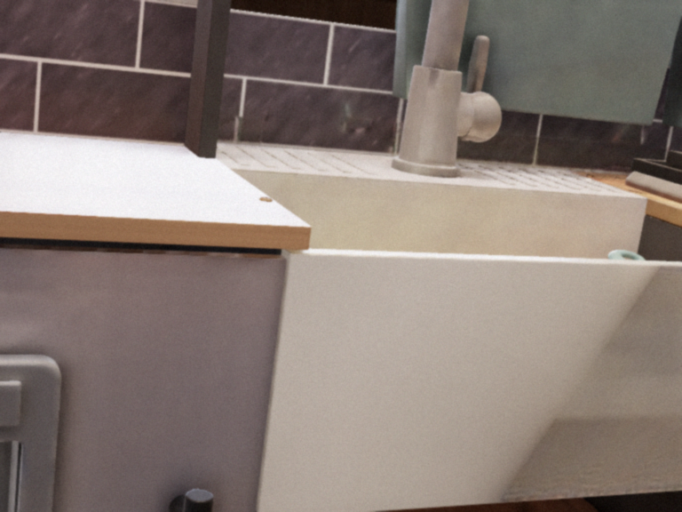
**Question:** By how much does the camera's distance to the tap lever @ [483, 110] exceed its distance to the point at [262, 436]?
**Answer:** 0.213 metres

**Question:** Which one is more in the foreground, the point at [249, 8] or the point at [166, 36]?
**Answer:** the point at [166, 36]

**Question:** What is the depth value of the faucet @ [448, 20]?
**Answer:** 0.730 metres

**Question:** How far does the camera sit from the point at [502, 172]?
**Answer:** 0.806 metres

